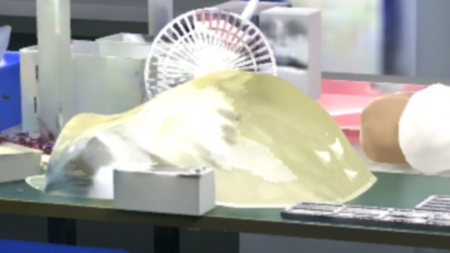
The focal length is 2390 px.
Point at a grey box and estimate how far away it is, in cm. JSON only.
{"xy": [197, 188], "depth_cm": 370.4}
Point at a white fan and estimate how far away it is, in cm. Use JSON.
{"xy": [216, 55], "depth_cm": 416.3}
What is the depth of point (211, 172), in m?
3.743
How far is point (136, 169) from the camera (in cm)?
374.8
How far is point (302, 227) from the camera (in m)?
3.662
